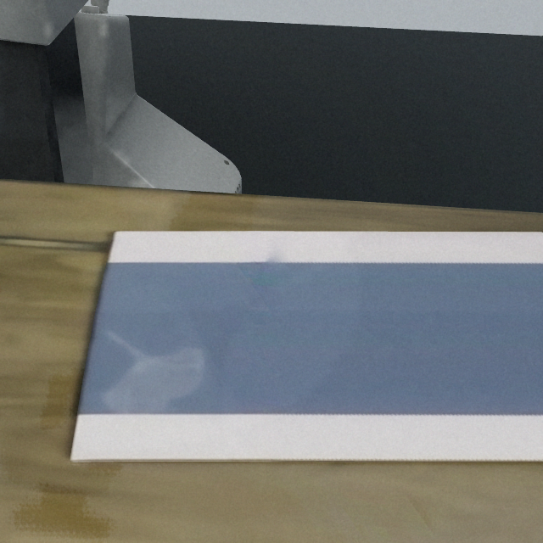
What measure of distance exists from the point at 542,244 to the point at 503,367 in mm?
188

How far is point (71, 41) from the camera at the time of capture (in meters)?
1.566

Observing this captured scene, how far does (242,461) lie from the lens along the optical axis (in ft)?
2.834

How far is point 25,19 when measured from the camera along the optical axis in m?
1.428

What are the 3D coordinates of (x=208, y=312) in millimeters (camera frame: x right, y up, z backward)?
(-58, -38, -1002)

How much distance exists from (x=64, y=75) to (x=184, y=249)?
23.16 inches

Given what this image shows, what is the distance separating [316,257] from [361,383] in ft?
0.579

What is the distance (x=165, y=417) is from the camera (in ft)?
2.949

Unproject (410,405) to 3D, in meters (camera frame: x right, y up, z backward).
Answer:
(0.116, -0.112, -0.910)

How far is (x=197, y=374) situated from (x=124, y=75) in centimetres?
101.7

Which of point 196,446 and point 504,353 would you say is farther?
point 504,353

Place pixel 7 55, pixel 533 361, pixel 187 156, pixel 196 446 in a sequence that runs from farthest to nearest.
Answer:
1. pixel 187 156
2. pixel 7 55
3. pixel 533 361
4. pixel 196 446

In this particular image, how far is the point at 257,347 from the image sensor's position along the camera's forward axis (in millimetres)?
965

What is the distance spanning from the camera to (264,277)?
104.2 cm

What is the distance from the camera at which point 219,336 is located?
38.44 inches

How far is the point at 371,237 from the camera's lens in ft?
3.577

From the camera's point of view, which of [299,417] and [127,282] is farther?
[127,282]
